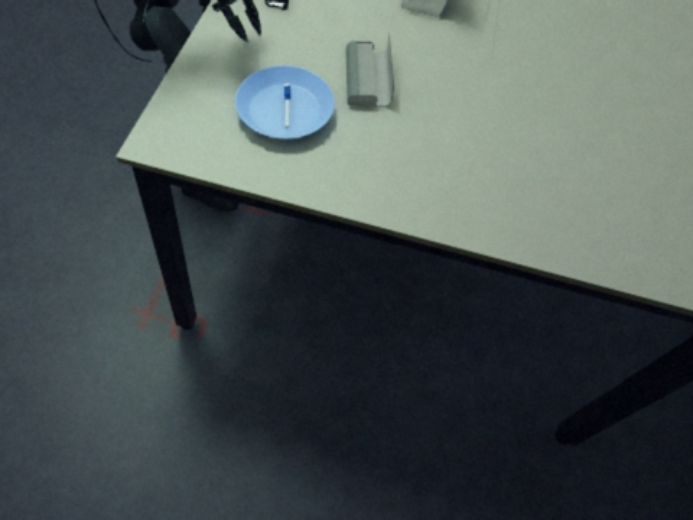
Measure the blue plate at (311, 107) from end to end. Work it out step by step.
Real size ≈ 18.7 cm
Edge pixels: (235, 101), (334, 101)
Size in the image = 334 − 235 = 99 px
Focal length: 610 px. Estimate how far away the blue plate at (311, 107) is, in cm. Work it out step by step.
Depth = focal length × real size ÷ size in the image = 610 × 18.7 ÷ 99 = 115.2 cm
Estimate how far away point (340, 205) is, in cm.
106.8
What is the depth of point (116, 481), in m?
1.58
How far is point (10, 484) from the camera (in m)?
1.57
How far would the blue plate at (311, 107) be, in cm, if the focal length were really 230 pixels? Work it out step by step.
Depth = focal length × real size ÷ size in the image = 230 × 18.7 ÷ 99 = 43.4 cm
